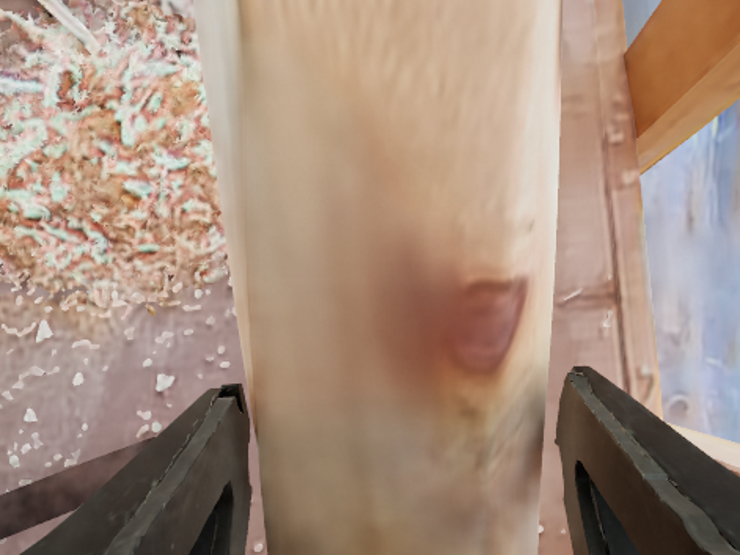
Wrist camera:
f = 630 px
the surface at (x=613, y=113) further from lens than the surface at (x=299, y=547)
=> yes
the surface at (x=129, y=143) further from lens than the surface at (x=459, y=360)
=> yes
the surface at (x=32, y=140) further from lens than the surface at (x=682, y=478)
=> yes
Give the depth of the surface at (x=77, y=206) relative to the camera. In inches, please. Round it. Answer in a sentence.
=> I'd estimate 12 inches.
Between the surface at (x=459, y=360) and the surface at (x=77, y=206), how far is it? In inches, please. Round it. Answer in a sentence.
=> The distance is about 11 inches.
